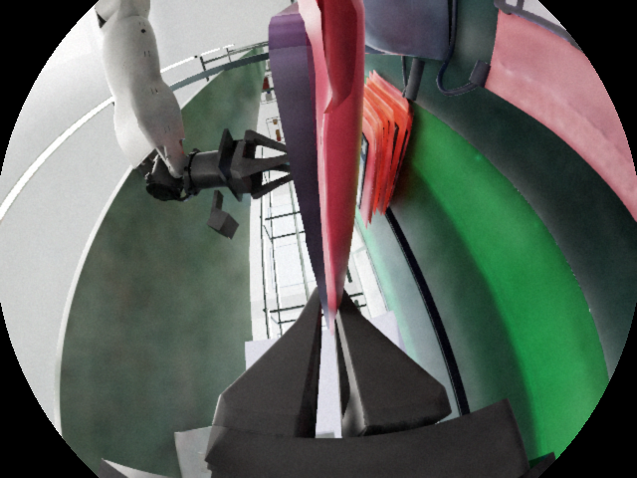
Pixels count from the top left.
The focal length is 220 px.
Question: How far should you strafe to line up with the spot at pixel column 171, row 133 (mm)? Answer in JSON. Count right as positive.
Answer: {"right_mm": -230}

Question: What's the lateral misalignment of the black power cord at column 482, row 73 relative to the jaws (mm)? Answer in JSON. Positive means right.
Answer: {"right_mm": 135}

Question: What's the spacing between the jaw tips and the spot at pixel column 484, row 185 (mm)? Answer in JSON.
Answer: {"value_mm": 236}

